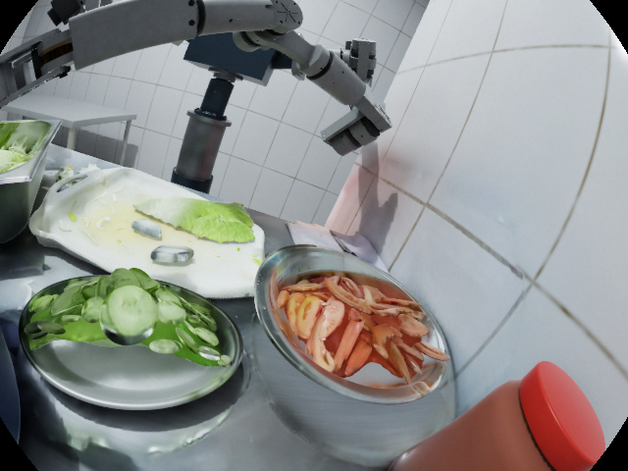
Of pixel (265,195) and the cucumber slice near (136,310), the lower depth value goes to the cucumber slice near (136,310).
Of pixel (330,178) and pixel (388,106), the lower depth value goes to pixel (388,106).
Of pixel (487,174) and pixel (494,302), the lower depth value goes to pixel (494,302).
